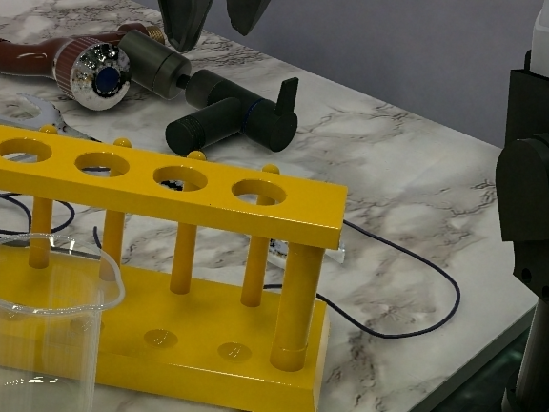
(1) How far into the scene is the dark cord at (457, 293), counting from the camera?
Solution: 28.3 inches.
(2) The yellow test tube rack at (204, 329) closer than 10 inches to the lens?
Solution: No.
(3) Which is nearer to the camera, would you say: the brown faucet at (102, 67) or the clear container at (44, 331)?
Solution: The clear container.
